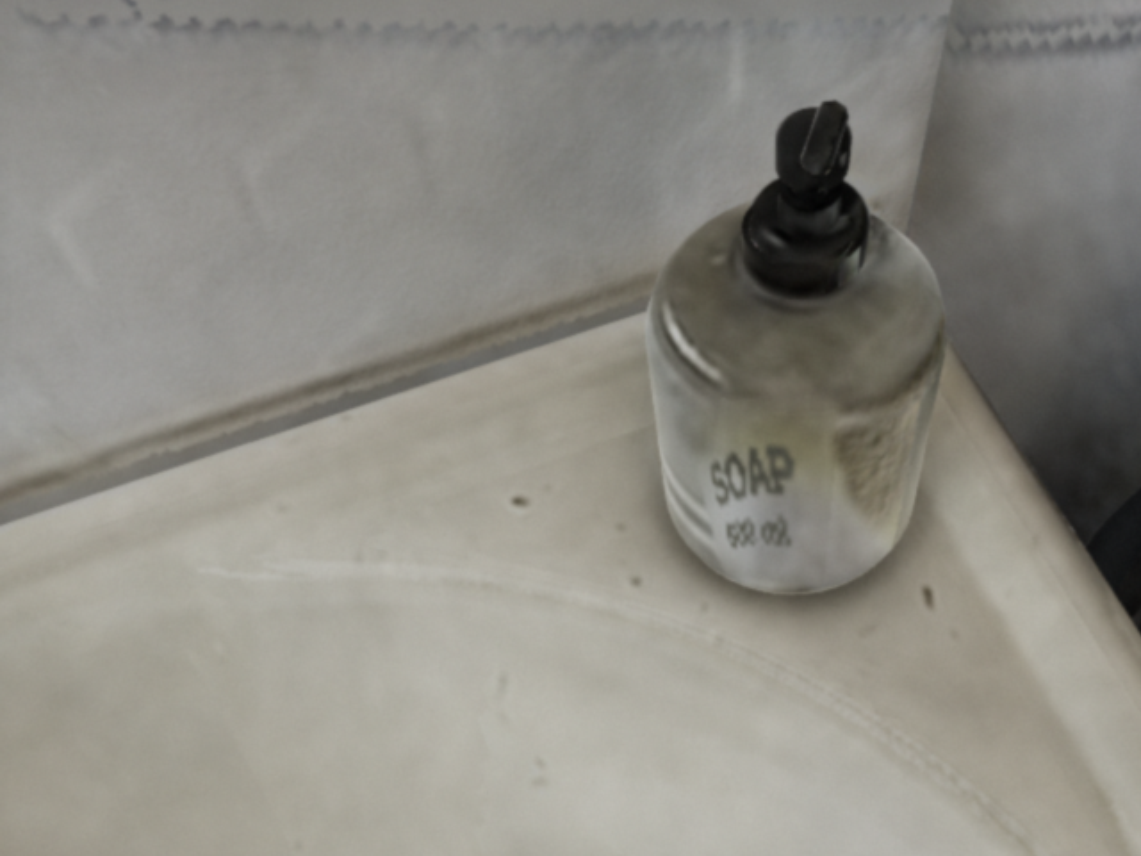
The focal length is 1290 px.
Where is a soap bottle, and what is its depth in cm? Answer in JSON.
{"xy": [792, 430], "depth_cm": 30.4}
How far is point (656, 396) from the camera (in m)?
0.333
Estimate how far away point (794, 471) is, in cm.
31.8
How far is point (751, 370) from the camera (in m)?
0.299
